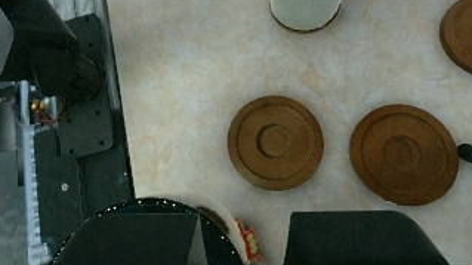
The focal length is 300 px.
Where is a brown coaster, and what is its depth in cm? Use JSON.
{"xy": [275, 142], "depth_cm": 34.6}
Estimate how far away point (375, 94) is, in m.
0.355
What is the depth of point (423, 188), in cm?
31.5
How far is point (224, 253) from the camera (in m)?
0.195
